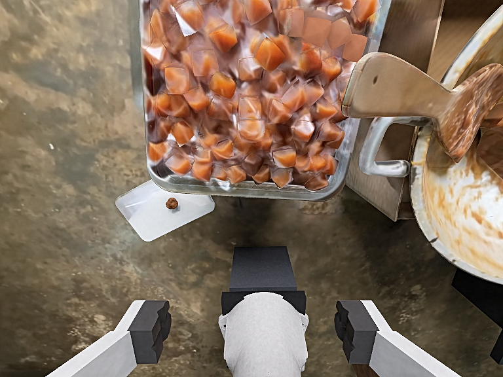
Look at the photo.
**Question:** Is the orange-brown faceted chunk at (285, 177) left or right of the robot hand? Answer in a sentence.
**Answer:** To grasp the orange-brown faceted chunk at (285, 177), the jaws have to slide right.

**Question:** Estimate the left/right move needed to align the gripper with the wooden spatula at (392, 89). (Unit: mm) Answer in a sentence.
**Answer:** Lining my fingers up with the wooden spatula at (392, 89) takes a sideways move of 96 millimetres to the right.

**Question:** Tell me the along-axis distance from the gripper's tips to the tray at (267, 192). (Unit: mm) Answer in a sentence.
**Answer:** Along the gripper's pointing direction, the tray at (267, 192) lies ahead of the fingertips by 190 millimetres.

